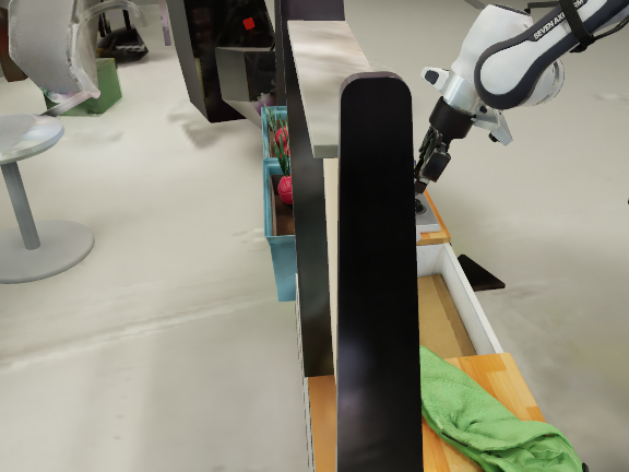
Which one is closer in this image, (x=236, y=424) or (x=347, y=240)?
(x=347, y=240)

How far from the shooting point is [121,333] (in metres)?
1.92

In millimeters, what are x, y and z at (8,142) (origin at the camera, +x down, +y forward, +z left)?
(-282, 2041, 924)

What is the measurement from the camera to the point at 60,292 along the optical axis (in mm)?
2119

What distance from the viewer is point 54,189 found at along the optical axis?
9.100ft

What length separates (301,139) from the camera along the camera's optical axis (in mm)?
719

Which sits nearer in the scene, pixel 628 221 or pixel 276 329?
pixel 276 329

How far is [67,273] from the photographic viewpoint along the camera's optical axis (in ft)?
7.25

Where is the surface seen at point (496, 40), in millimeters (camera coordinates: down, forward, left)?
(-316, 1052, -295)

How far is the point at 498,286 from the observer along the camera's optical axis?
6.600 feet

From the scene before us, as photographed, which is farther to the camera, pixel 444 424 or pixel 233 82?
pixel 233 82

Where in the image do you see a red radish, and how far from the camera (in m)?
[284, 192], 1.044 m

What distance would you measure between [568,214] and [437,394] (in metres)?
1.79

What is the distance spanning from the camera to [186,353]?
72.08 inches

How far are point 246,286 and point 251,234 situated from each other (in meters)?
0.33

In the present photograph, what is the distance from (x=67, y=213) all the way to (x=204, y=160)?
656mm

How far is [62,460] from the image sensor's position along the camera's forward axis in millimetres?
1529

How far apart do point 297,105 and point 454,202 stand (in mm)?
1911
